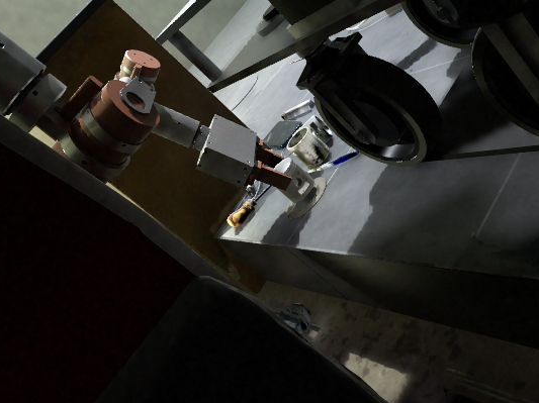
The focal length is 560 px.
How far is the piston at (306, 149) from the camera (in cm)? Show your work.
True size ≈ 5.4 cm
Endpoints: (298, 158), (318, 138)
Size in pixels = sqrt((318 - 298)^2 + (158 - 138)^2) = 28 px
Distance from the camera = focal length * true size / size in pixels = 560 * 5.4 / 28 = 108.0 cm
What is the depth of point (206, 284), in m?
0.383
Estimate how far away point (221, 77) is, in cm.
73.2
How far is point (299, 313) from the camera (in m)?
1.078
